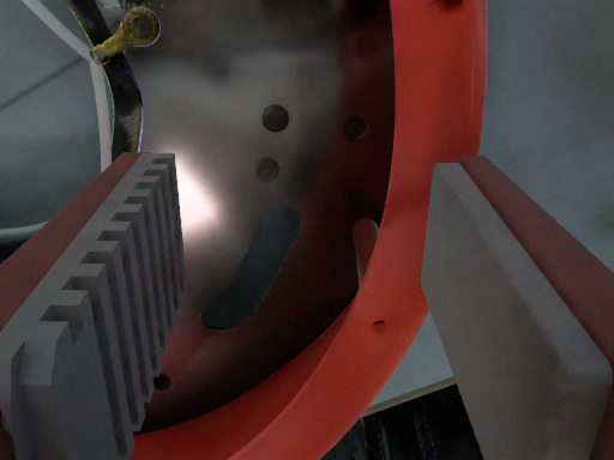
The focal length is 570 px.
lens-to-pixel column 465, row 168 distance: 6.9 cm
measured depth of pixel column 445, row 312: 6.6 cm
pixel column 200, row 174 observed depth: 13.5 cm
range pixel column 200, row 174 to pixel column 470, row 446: 63.1 cm
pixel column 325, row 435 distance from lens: 11.5 cm
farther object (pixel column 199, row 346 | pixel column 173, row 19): Pixel column 199, row 346
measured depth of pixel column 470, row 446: 66.5 cm
